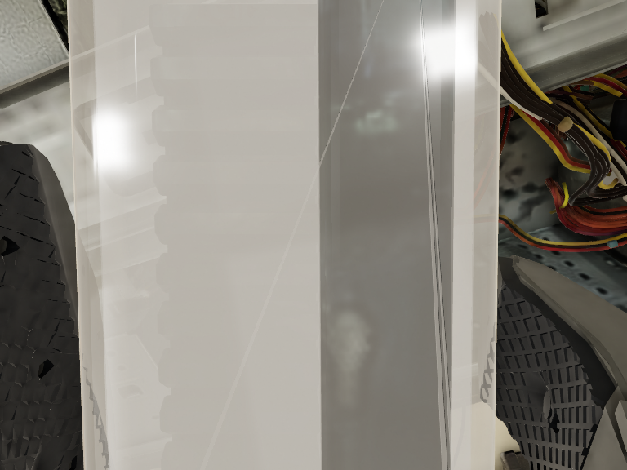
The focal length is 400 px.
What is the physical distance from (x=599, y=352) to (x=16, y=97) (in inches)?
8.19

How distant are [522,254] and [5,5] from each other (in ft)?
1.22

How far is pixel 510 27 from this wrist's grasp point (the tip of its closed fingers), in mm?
142

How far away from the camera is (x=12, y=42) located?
171 millimetres

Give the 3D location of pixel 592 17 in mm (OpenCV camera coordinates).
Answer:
(108, -84, 155)

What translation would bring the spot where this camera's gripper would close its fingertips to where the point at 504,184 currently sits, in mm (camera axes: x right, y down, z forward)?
(171, -54, 268)

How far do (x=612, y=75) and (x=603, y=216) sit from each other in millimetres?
98

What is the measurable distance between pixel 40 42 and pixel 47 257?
0.17 m

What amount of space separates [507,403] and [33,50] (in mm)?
215

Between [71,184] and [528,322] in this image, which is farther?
[71,184]

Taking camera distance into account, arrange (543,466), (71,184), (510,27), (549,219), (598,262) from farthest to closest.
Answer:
1. (549,219)
2. (598,262)
3. (71,184)
4. (510,27)
5. (543,466)

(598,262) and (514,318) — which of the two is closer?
(514,318)

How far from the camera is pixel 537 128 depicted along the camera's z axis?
0.619 feet

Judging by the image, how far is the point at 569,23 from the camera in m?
0.15

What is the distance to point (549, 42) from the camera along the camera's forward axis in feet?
0.52

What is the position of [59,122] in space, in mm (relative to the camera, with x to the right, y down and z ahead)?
(-106, -47, 167)

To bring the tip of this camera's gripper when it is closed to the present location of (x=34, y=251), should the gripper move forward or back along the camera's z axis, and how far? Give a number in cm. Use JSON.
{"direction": "back", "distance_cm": 2.9}

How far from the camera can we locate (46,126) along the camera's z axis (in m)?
0.17

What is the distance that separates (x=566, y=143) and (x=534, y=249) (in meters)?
0.09

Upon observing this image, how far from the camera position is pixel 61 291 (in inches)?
2.22

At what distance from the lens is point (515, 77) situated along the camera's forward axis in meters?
0.16

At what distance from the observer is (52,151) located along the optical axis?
172 mm

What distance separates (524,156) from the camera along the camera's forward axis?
0.34 meters

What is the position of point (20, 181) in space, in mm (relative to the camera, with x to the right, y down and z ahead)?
(-36, -7, 49)

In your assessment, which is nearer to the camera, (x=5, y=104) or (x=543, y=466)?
(x=543, y=466)

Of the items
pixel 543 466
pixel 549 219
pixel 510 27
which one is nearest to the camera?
pixel 543 466

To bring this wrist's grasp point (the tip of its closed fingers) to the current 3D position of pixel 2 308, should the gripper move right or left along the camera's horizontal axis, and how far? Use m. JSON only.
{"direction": "left", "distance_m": 0.033}
